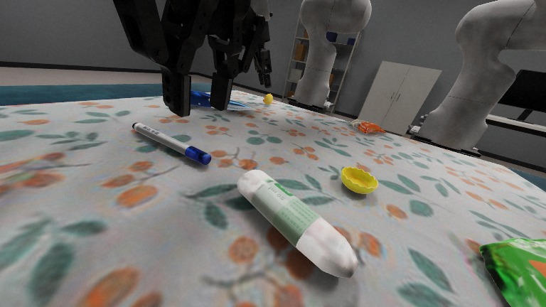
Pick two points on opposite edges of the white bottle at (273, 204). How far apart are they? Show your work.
Physical size ≈ 3.3 cm
Endpoints: (264, 216), (287, 189)
Size in the image = sqrt((287 - 264)^2 + (216 - 189)^2) = 35 px
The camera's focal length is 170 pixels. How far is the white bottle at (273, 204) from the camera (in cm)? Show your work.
Distance = focal length * physical size / size in the image = 170 * 3.3 / 35 = 16.0 cm
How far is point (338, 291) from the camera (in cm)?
12.2
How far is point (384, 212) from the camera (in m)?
0.206
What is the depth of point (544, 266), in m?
0.142
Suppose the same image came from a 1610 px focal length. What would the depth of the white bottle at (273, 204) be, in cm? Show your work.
Distance = focal length * physical size / size in the image = 1610 * 3.3 / 35 = 151.8 cm
